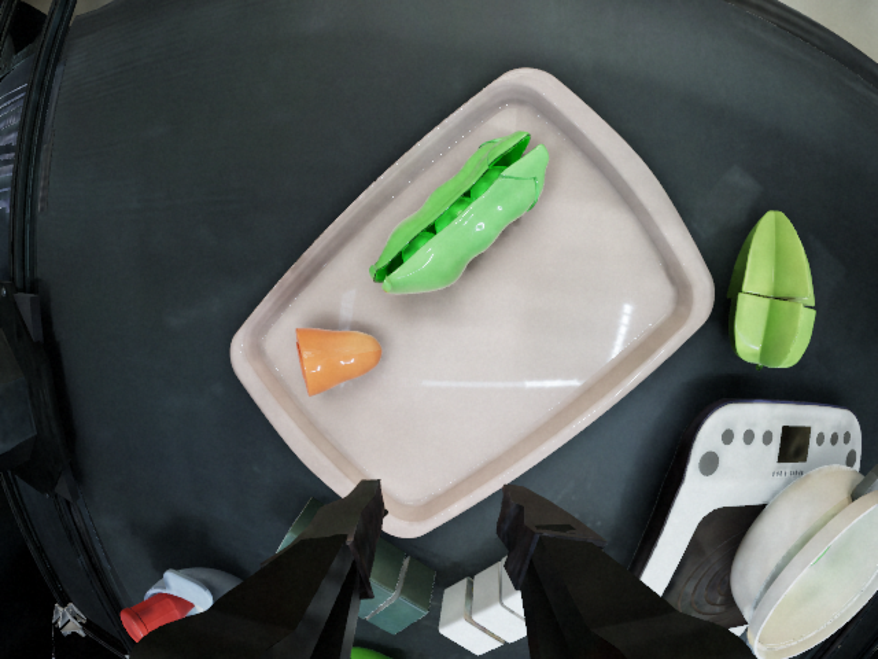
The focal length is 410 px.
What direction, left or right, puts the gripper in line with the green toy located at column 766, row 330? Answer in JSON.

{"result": "right"}

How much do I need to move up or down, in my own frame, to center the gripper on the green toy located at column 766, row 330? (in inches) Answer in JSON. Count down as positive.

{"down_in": -1.3}

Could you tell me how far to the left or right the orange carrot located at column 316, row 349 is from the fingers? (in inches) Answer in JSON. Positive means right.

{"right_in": -2.2}

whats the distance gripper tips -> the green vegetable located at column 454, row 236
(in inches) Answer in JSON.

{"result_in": 3.8}

